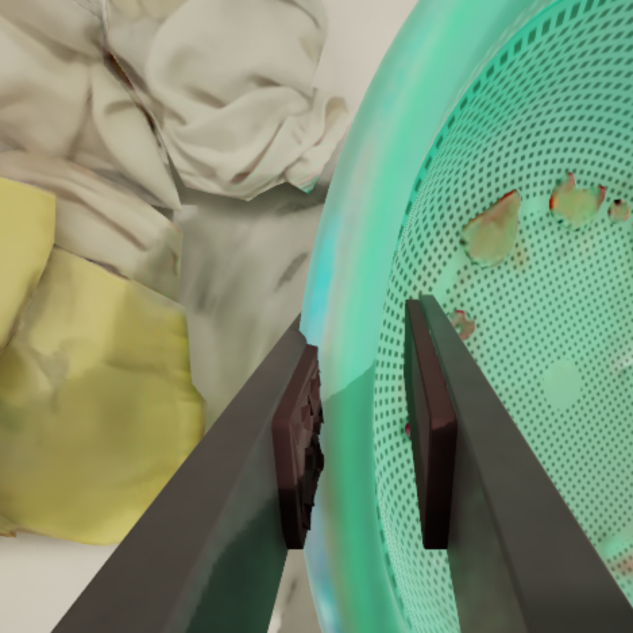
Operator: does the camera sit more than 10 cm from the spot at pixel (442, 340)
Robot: No
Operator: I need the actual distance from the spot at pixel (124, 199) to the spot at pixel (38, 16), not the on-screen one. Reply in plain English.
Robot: Measured in 3D, the distance from the spot at pixel (124, 199) to the spot at pixel (38, 16) is 11.3 cm.
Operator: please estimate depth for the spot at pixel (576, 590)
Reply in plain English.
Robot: The spot at pixel (576, 590) is at a depth of 2.2 cm.
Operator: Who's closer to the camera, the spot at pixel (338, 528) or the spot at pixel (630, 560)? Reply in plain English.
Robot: Looking at the spot at pixel (338, 528) and the spot at pixel (630, 560), the camera sits closer to the spot at pixel (338, 528).
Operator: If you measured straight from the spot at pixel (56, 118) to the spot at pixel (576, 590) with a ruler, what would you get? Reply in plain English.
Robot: A straight line from the spot at pixel (56, 118) to the spot at pixel (576, 590) would be 37.2 cm long.
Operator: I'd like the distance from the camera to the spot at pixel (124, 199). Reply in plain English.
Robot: From the lens, the spot at pixel (124, 199) is about 31.1 cm away.
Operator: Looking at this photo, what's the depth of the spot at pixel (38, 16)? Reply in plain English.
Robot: From the viewpoint of this photo, the spot at pixel (38, 16) is 31.3 cm away.
